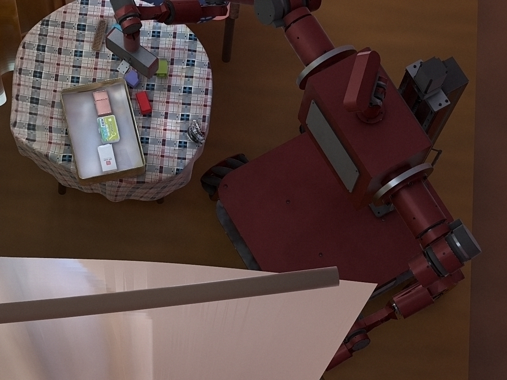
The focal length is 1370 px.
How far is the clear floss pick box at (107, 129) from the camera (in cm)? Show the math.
True span ≈ 8.2 cm
Edges: (105, 116), (111, 143)
Span in the image = √((111 - 105)² + (143 - 116)²) = 28 px
Distance = focal length · true span / span in the image = 1370 · 8.2 / 28 = 401.2 cm
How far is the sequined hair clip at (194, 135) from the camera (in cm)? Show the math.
True span ≈ 6.4 cm
Edges: (190, 125), (199, 145)
Span in the image = √((199 - 190)² + (145 - 125)²) = 22 px
Distance = focal length · true span / span in the image = 1370 · 6.4 / 22 = 398.5 cm
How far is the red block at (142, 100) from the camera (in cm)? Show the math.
True span ≈ 6.7 cm
Edges: (139, 92), (147, 113)
Span in the image = √((147 - 139)² + (113 - 92)²) = 22 px
Distance = focal length · true span / span in the image = 1370 · 6.7 / 22 = 417.2 cm
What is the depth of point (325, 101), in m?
3.40
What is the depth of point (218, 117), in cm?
464.9
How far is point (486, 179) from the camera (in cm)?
464.3
